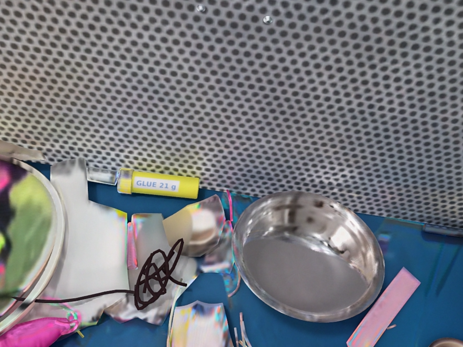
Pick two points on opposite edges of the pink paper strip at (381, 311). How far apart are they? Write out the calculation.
Actual size ≈ 2.6 cm
Edge pixels: (373, 305), (392, 319)
Apparent size = sqrt((392 - 373)^2 + (319 - 305)^2) = 24 px
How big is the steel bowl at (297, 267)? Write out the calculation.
Actual size ≈ 16.9 cm
Edge pixels: (236, 221), (379, 292)
Apparent size = sqrt((379 - 236)^2 + (292 - 221)^2) = 160 px
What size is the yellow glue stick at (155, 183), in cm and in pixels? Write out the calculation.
Actual size ≈ 8.1 cm
Edge pixels: (131, 181), (198, 188)
Apparent size = sqrt((198 - 131)^2 + (188 - 181)^2) = 67 px
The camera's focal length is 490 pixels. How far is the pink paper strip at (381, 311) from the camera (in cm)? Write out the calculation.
Distance = focal length * actual size / apparent size = 490 * 2.6 / 24 = 53.1 cm
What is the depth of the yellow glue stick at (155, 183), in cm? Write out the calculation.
Distance = focal length * actual size / apparent size = 490 * 8.1 / 67 = 59.2 cm
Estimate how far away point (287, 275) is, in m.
0.57
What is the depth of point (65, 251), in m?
0.52
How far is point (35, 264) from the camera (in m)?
0.49
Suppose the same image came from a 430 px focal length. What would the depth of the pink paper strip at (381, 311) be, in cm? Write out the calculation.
Distance = focal length * actual size / apparent size = 430 * 2.6 / 24 = 46.6 cm
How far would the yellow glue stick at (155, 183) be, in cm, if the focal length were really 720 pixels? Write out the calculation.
Distance = focal length * actual size / apparent size = 720 * 8.1 / 67 = 87.0 cm
